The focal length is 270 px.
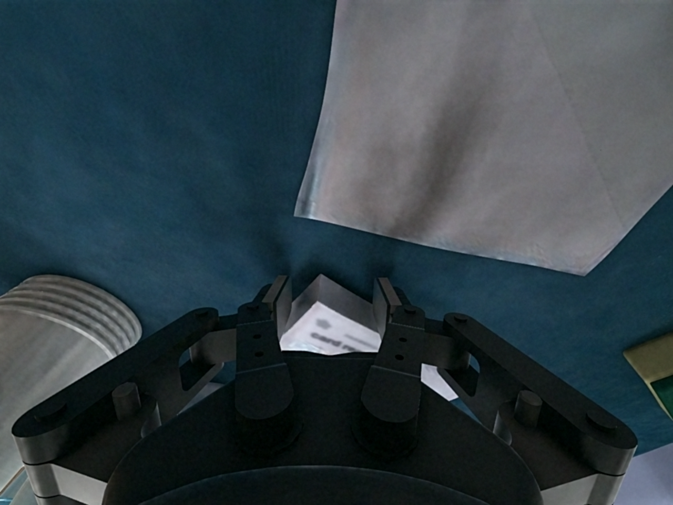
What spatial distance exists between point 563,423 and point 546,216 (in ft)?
0.323

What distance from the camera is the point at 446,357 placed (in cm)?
10.6

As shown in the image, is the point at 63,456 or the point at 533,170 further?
the point at 533,170

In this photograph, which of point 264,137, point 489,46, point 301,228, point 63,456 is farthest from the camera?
point 301,228

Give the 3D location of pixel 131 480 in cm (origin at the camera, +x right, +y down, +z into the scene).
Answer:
(-3.7, 4.1, 4.9)

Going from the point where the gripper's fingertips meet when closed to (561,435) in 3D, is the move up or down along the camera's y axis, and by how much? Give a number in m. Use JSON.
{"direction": "down", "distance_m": 0.019}

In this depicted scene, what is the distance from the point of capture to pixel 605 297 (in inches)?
6.44

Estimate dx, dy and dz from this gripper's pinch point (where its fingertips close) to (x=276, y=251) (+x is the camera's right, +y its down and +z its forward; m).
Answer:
(-0.031, -0.025, -0.002)

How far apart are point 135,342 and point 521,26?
0.869ft

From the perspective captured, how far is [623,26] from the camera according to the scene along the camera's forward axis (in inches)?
3.47

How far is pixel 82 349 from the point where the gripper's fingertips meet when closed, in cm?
14.5

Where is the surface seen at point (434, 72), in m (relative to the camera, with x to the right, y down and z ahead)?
(0.035, -0.064, 0.097)

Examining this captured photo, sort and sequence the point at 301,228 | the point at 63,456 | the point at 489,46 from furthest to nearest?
the point at 301,228
the point at 489,46
the point at 63,456

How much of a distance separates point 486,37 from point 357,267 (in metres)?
0.110

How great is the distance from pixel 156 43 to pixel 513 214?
161 mm

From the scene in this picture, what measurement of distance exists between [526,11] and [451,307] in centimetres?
14.1

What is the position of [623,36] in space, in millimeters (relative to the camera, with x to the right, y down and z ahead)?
(94, -71, 90)

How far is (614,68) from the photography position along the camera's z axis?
95 millimetres

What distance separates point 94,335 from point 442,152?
0.692 feet

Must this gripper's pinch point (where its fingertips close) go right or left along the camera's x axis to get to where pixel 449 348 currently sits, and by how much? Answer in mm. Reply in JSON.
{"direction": "right", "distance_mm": 45}

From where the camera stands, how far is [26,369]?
0.442 feet

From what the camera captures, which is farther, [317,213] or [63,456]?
[317,213]

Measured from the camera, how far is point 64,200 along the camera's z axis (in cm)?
13.7

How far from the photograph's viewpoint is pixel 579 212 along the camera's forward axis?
128 millimetres

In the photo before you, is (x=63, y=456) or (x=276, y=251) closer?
(x=63, y=456)

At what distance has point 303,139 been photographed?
0.379 ft

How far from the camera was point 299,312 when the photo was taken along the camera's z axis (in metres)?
0.151
